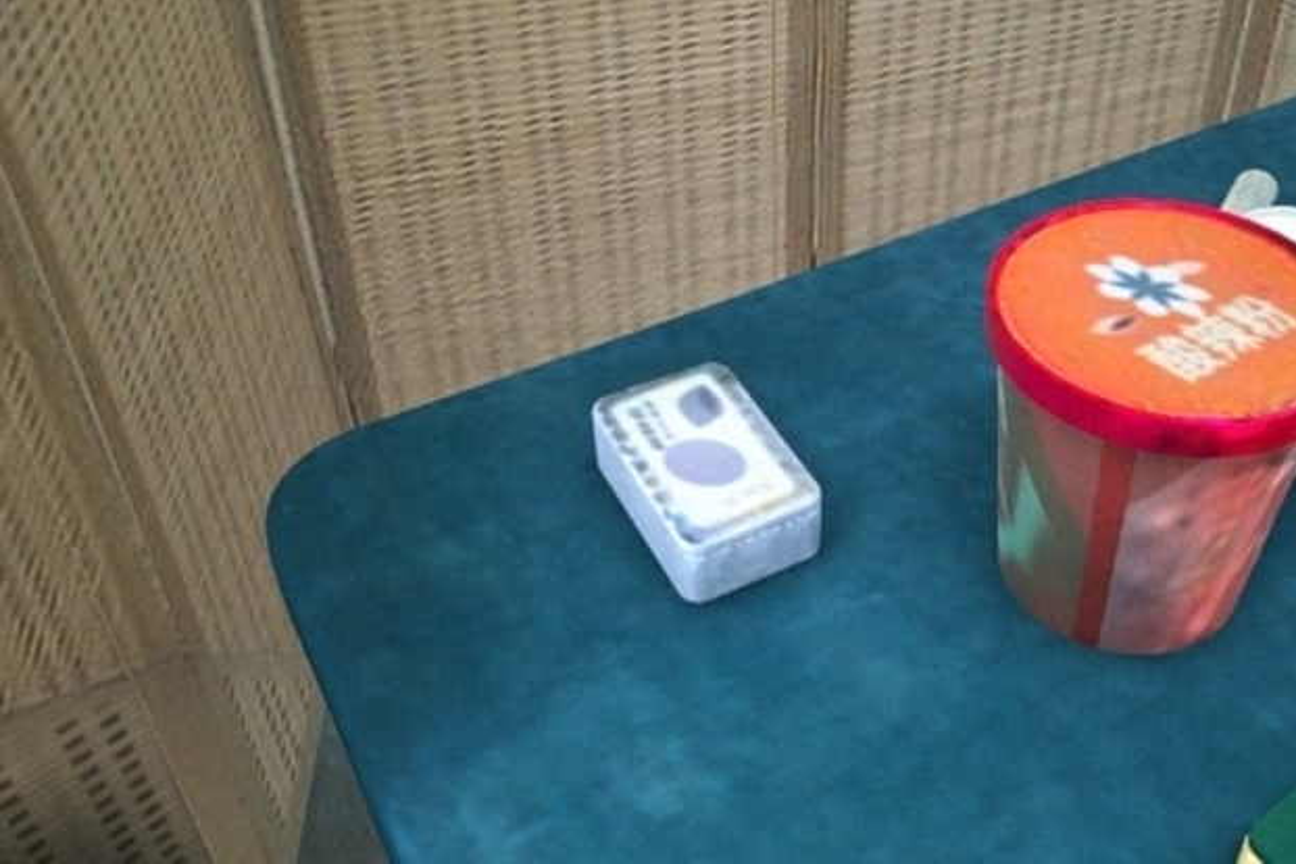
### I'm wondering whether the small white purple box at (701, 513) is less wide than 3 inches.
yes

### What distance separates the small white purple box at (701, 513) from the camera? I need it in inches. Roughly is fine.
20 inches

